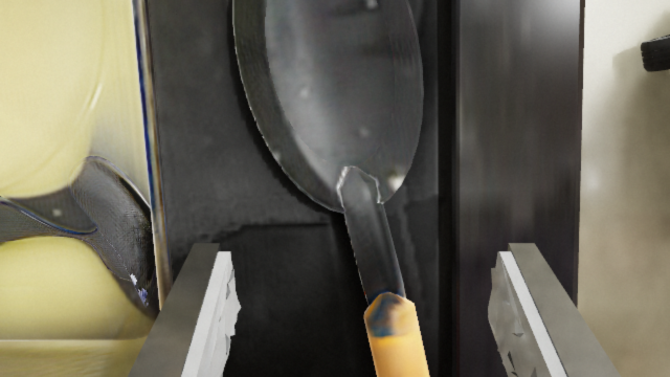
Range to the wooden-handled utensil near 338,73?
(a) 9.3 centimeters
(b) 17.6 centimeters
b
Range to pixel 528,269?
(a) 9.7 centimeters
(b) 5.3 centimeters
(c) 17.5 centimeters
a
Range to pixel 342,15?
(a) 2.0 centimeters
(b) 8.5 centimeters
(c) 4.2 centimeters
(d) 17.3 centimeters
d
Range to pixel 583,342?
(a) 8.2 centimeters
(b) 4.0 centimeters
a
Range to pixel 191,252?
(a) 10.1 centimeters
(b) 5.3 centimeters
a
